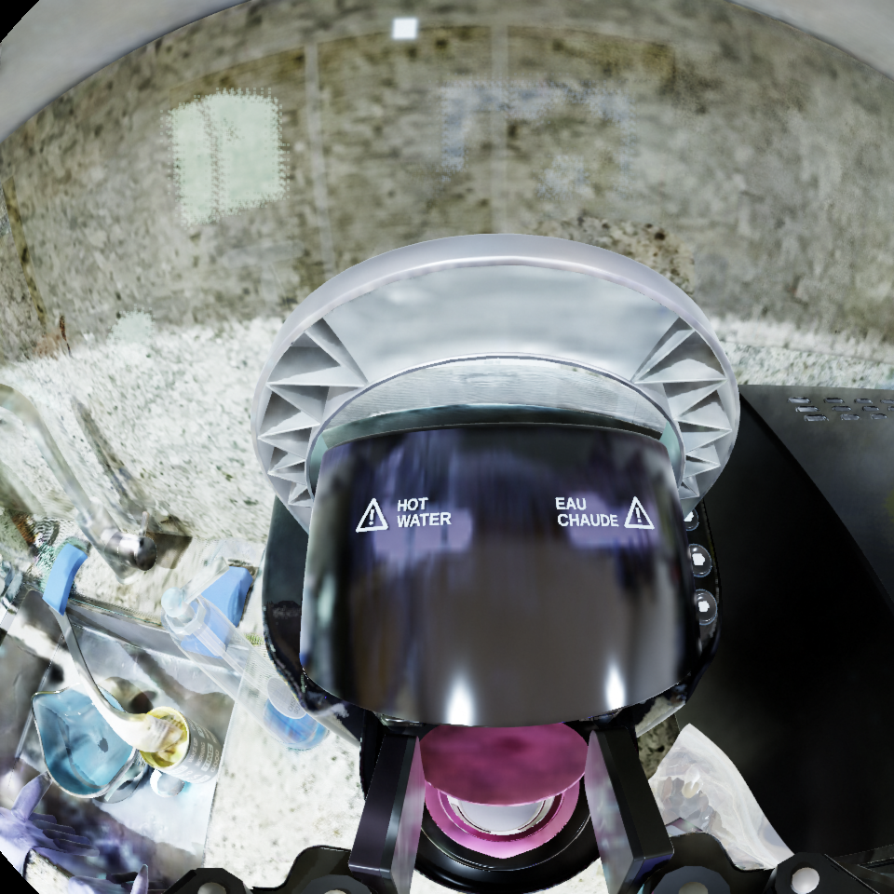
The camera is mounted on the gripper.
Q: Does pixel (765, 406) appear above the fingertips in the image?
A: Yes.
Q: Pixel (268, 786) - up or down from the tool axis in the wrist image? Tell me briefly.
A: In the picture, down.
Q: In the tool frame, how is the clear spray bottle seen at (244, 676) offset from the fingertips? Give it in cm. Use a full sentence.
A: Move the gripper 17.1 cm left, 10.8 cm down and 13.9 cm forward.
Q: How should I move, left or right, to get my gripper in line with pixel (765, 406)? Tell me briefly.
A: Right, judging by the image.
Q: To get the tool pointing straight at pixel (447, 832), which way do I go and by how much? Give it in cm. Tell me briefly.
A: Roughly 1.7 cm left and 5.3 cm down.
